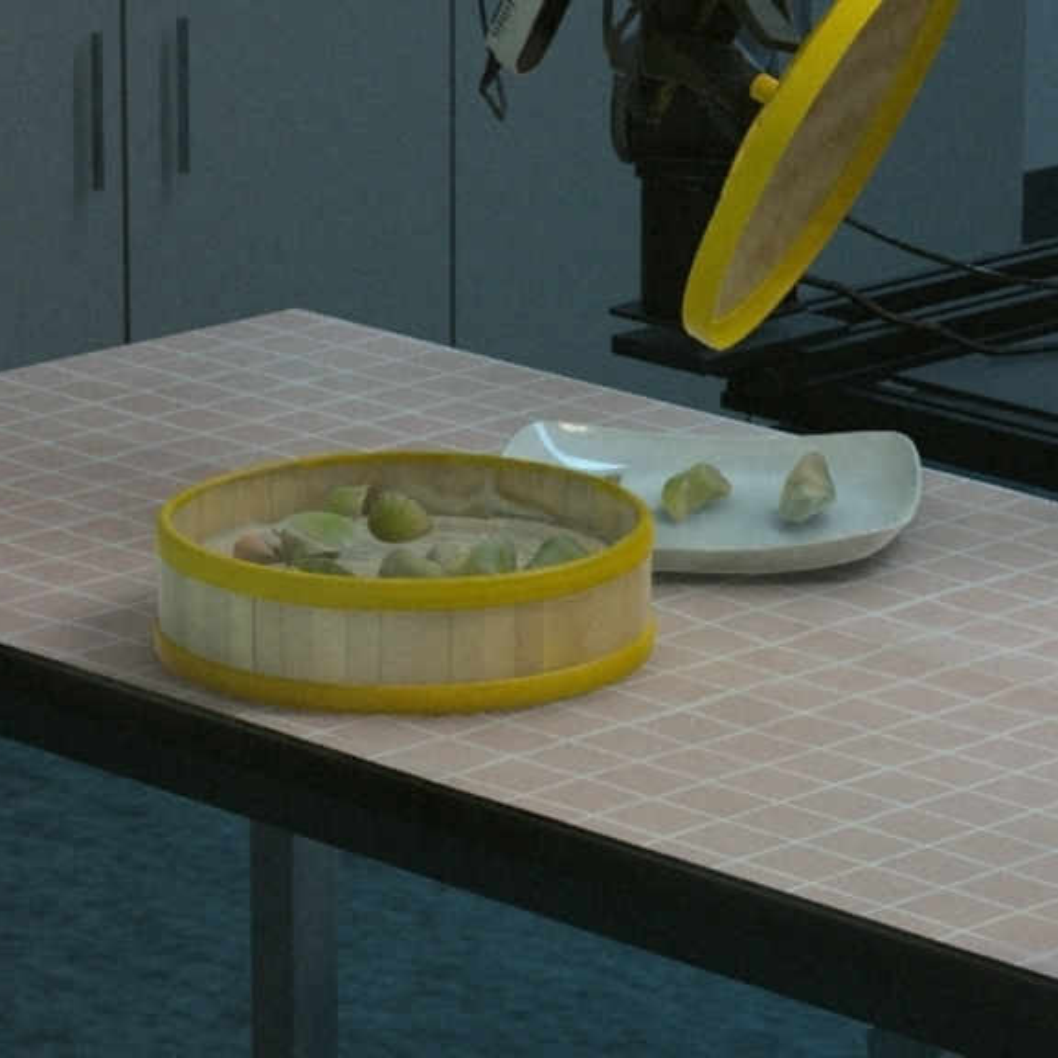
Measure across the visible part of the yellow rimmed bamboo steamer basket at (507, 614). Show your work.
Physical span ≈ 25.0 cm
Edge pixels: (157, 584), (649, 584)
Span in the image = 649 − 157 = 492 px
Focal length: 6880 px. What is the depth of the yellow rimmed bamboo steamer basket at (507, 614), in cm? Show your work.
Distance from the camera = focal length × physical span ÷ span in the image = 6880 × 25.0 ÷ 492 = 349.6 cm
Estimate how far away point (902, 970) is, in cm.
313.5
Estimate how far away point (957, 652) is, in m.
3.553
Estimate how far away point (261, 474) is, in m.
3.629
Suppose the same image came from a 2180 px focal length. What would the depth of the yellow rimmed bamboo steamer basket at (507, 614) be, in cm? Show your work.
Distance from the camera = focal length × physical span ÷ span in the image = 2180 × 25.0 ÷ 492 = 110.8 cm
